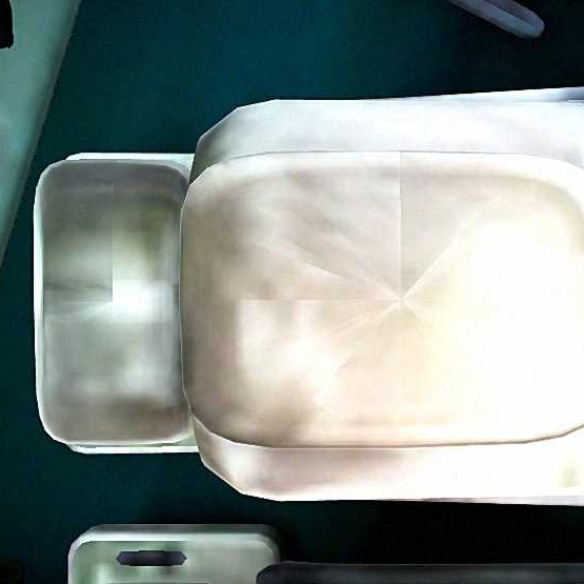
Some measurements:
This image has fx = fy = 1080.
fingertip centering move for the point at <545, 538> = right 9.4 centimeters, down 6.3 centimeters
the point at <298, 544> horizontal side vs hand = right
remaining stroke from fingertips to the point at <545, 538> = 9.8 centimeters
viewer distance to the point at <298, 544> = 31.7 centimeters
